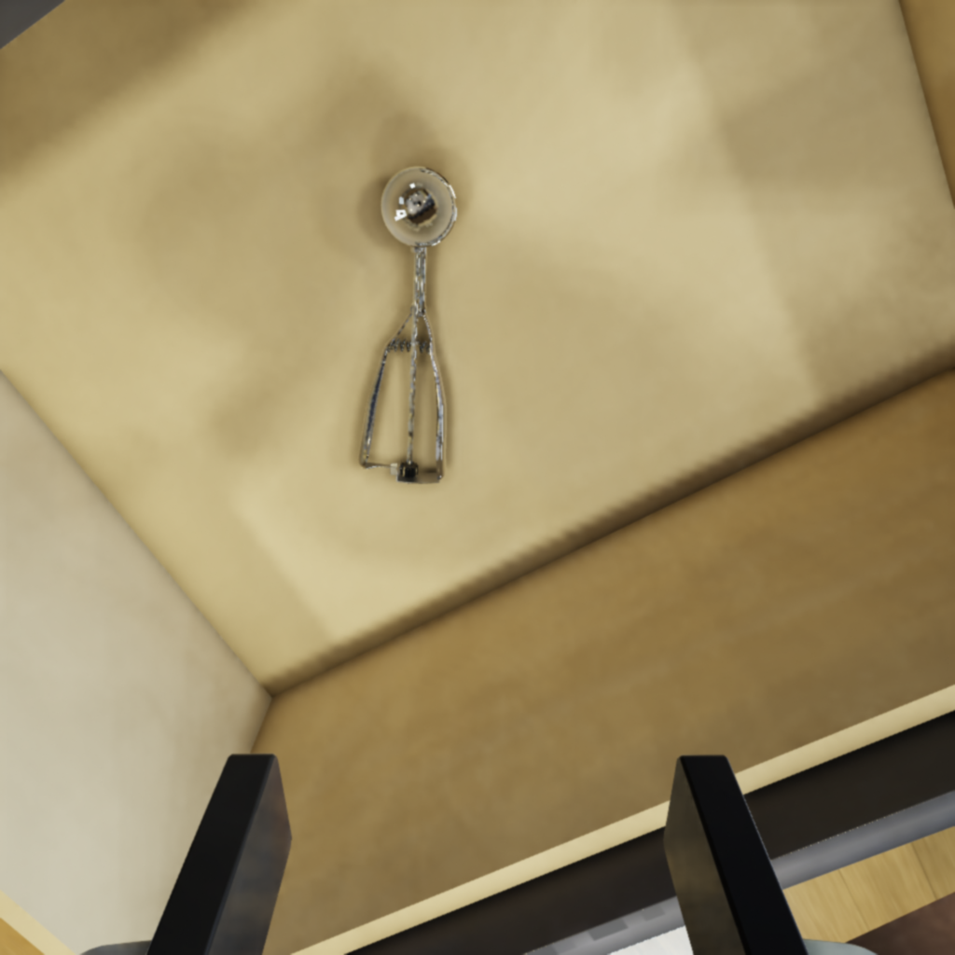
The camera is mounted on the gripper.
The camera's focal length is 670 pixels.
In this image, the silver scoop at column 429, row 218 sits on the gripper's left.
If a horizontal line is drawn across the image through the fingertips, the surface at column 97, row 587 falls above it.
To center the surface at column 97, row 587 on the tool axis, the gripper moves 0.25 metres to the left and 0.16 metres down.
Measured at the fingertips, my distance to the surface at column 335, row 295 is 0.38 metres.
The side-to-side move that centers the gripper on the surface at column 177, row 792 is 0.19 metres to the left.
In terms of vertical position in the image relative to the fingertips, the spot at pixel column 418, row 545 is further up.
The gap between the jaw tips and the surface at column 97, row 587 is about 0.42 metres.
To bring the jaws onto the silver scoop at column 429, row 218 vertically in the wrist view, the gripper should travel 0.06 metres up.
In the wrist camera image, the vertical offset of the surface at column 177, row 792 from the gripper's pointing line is 0.27 metres down.
